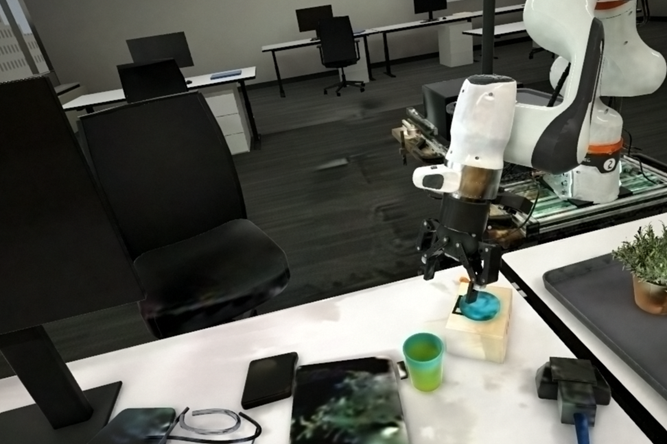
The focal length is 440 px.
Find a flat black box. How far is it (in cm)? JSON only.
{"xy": [270, 379], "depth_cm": 76.3}
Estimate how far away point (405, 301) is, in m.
0.927
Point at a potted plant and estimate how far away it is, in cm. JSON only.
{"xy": [651, 284], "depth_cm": 75.3}
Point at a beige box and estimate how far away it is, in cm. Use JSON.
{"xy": [482, 336], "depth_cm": 73.4}
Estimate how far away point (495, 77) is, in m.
0.622
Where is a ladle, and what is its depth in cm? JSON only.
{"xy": [584, 380], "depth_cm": 64.1}
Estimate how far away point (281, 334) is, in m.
0.888
